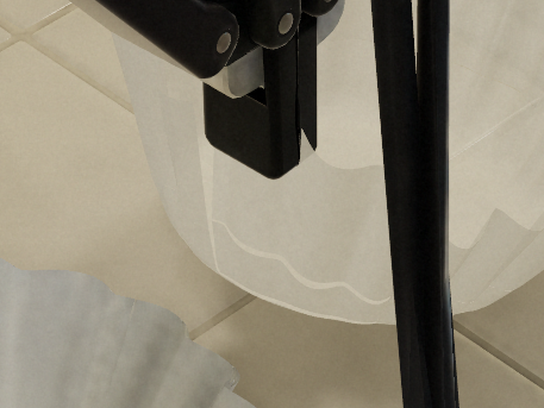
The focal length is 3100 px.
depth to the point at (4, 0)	804 millimetres.
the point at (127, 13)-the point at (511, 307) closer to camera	The point at (127, 13).
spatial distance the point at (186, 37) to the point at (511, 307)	152 millimetres.
